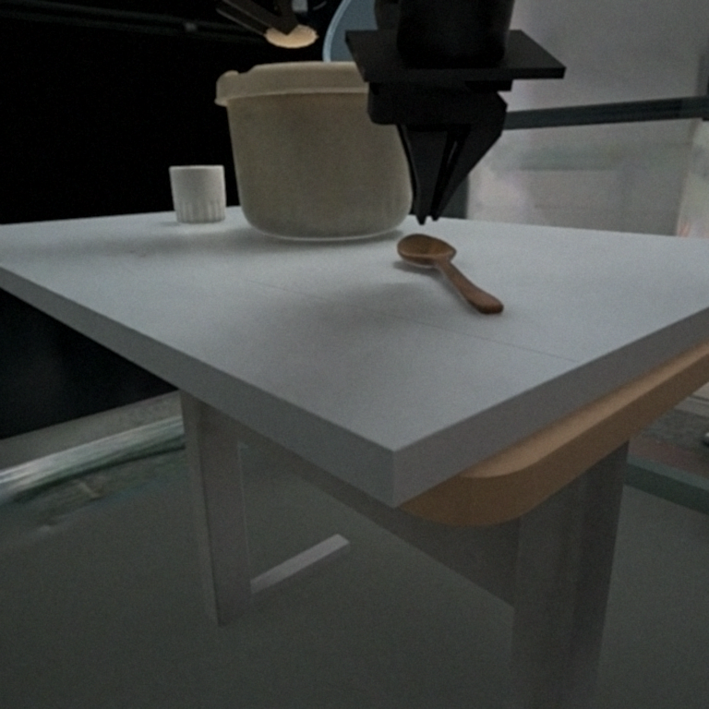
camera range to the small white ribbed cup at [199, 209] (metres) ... 0.744
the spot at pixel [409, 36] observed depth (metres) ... 0.299
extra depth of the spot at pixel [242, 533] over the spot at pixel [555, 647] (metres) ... 0.528
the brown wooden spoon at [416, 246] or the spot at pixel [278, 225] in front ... brown wooden spoon at [416, 246]
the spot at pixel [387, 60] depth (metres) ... 0.299
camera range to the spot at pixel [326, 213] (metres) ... 0.551
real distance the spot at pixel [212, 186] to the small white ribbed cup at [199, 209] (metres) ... 0.032
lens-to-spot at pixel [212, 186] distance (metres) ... 0.744
